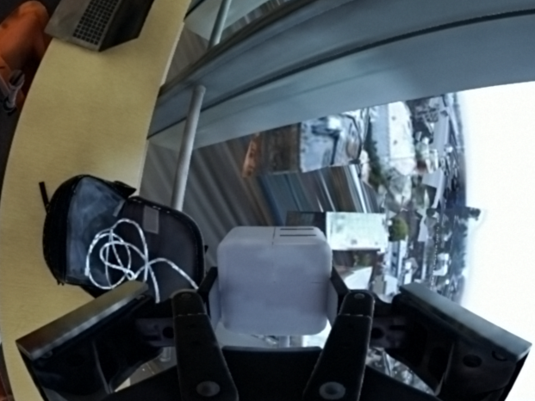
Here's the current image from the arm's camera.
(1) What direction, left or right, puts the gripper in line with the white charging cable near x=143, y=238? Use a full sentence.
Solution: In the photo, the white charging cable near x=143, y=238 is found to the left of the gripper.
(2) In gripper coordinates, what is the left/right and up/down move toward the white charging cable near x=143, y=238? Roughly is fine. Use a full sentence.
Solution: The alignment correction needed for the white charging cable near x=143, y=238 in the gripper's frame is 19 cm left and 4 cm down.
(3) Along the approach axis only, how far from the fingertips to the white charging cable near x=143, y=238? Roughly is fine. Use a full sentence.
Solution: Ignoring sideways offset, the white charging cable near x=143, y=238 is ahead of the fingertips along the gripper's pointing direction by 20 cm.
